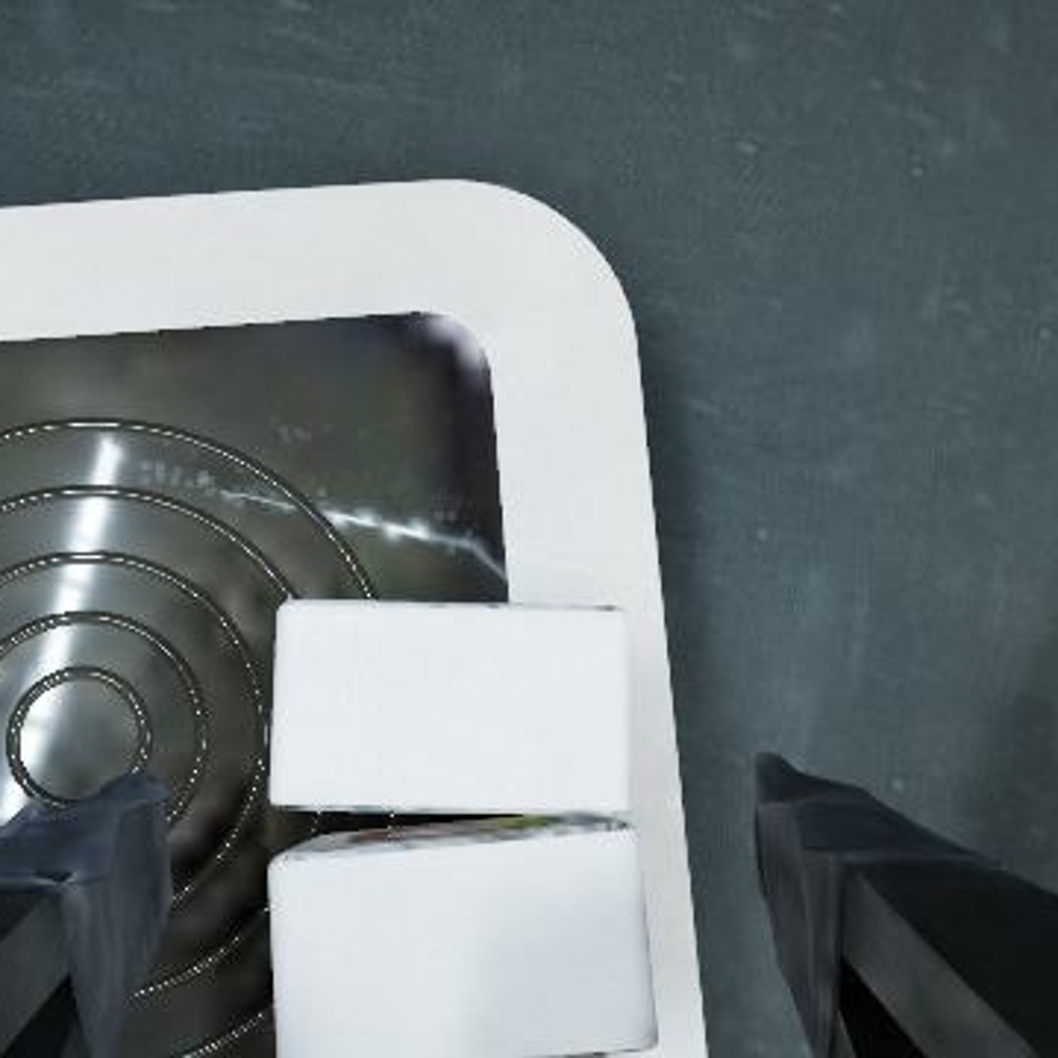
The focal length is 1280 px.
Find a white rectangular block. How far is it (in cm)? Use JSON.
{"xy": [509, 721], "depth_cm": 13.0}
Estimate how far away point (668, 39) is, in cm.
22.0
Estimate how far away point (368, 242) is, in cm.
17.8
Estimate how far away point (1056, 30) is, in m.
0.220
